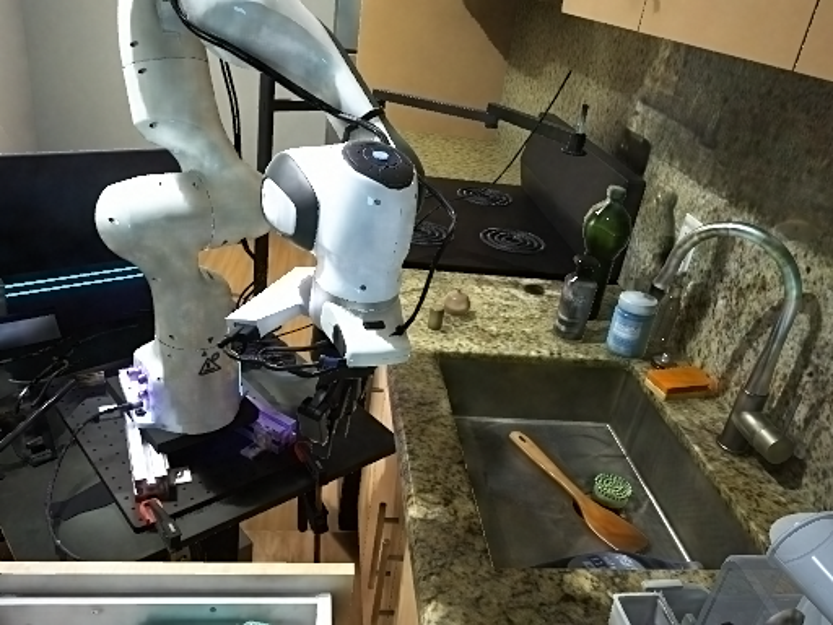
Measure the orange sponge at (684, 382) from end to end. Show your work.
Actual size ≈ 10.7 cm
Edges: (647, 387), (706, 380)
Size in pixels = √((706 − 647)² + (387 − 380)²) = 59 px
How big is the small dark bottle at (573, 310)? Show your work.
Actual size ≈ 15.5 cm
Edges: (566, 340), (585, 267)
Size in pixels = √((585 − 566)² + (340 − 267)²) = 75 px
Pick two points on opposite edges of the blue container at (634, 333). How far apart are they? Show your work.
Actual size ≈ 7.6 cm
Edges: (610, 328), (649, 337)
Size in pixels = √((649 − 610)² + (337 − 328)²) = 40 px
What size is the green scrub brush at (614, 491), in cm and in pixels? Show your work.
Actual size ≈ 6.0 cm
Edges: (593, 485), (627, 496)
Size in pixels = √((627 − 593)² + (496 − 485)²) = 36 px
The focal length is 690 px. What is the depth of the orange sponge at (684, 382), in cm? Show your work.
Depth = focal length × actual size ÷ size in pixels = 690 × 10.7 ÷ 59 = 125.1 cm
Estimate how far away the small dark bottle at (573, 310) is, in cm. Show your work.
Depth = focal length × actual size ÷ size in pixels = 690 × 15.5 ÷ 75 = 142.6 cm
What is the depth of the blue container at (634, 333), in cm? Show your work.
Depth = focal length × actual size ÷ size in pixels = 690 × 7.6 ÷ 40 = 131.1 cm
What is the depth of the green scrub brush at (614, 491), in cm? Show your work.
Depth = focal length × actual size ÷ size in pixels = 690 × 6.0 ÷ 36 = 115.0 cm
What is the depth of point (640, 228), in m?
1.612
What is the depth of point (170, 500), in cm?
100.0
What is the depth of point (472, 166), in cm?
254.9
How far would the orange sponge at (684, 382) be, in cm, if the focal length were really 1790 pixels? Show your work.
Depth = focal length × actual size ÷ size in pixels = 1790 × 10.7 ÷ 59 = 324.6 cm
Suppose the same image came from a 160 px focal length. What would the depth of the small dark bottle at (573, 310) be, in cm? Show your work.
Depth = focal length × actual size ÷ size in pixels = 160 × 15.5 ÷ 75 = 33.1 cm
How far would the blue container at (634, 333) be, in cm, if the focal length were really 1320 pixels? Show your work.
Depth = focal length × actual size ÷ size in pixels = 1320 × 7.6 ÷ 40 = 250.8 cm
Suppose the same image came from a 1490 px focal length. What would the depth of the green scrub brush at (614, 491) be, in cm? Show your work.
Depth = focal length × actual size ÷ size in pixels = 1490 × 6.0 ÷ 36 = 248.3 cm
